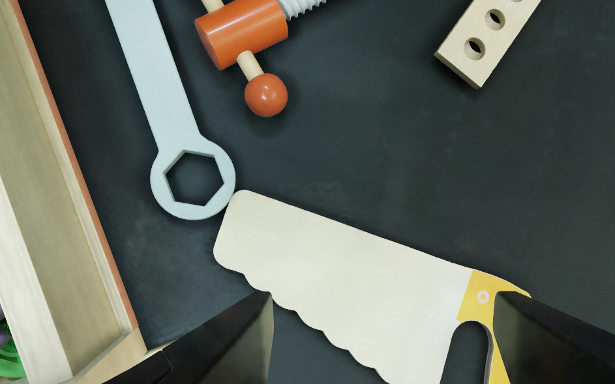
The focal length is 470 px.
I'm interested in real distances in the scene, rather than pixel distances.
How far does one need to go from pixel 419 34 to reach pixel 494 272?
13.1cm

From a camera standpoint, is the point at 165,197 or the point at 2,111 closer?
the point at 2,111

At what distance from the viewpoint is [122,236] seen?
0.703ft

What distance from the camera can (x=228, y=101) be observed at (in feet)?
0.743

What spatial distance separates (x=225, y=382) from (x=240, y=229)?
14.5 centimetres

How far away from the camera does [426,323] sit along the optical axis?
0.749 ft

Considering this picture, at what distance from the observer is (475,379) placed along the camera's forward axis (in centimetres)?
23.6

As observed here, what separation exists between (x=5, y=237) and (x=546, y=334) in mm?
145

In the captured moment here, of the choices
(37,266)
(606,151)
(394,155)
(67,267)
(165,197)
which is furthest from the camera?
(606,151)

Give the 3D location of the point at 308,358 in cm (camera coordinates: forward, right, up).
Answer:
(22.4, 0.0, -8.0)

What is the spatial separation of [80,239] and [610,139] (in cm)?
27.6

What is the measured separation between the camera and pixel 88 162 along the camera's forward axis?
0.214 m

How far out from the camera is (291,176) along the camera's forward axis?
0.229 metres

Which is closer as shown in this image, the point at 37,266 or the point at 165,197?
the point at 37,266

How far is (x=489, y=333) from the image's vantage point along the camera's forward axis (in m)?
0.235

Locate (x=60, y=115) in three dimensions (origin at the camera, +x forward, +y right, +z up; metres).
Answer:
(0.214, -0.112, 0.035)

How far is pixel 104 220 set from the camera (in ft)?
0.700
